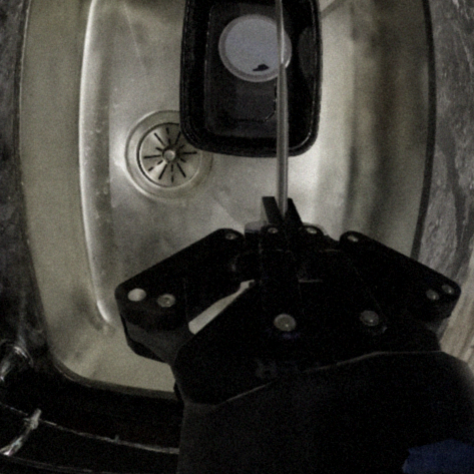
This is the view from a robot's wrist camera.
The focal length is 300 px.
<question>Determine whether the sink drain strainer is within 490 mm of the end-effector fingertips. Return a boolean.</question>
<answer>True</answer>
